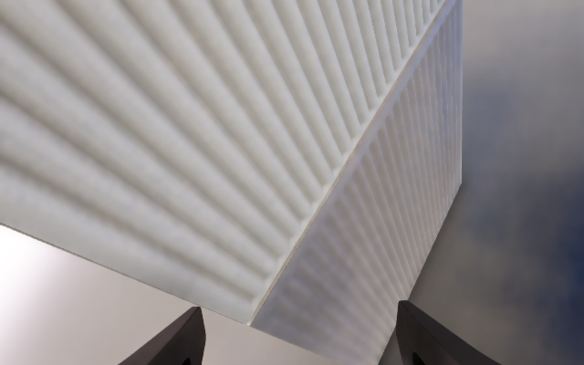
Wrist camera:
The gap from the gripper tips to the point at (411,7) is around 10.5 centimeters.
The gap from the gripper tips to the point at (380,162) is around 6.0 centimeters.
The gap from the gripper tips to the point at (432,36) is around 11.1 centimeters.
